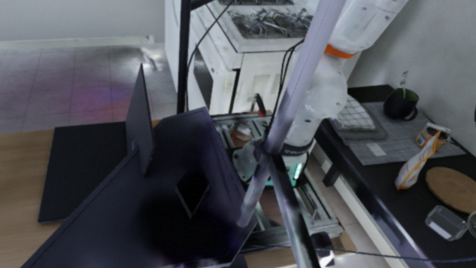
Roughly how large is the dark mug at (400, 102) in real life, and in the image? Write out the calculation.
Physical size ≈ 13.1 cm
Opposite edges: (399, 119), (401, 88)
Size in pixels = √((401 - 399)² + (119 - 88)²) = 31 px
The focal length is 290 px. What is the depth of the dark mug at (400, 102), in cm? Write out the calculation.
Distance = focal length · physical size / size in pixels = 290 · 13.1 / 31 = 122.5 cm
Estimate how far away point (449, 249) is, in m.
0.81
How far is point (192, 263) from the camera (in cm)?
59.6
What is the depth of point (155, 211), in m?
0.68
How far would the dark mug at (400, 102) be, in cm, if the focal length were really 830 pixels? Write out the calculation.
Distance = focal length · physical size / size in pixels = 830 · 13.1 / 31 = 350.7 cm
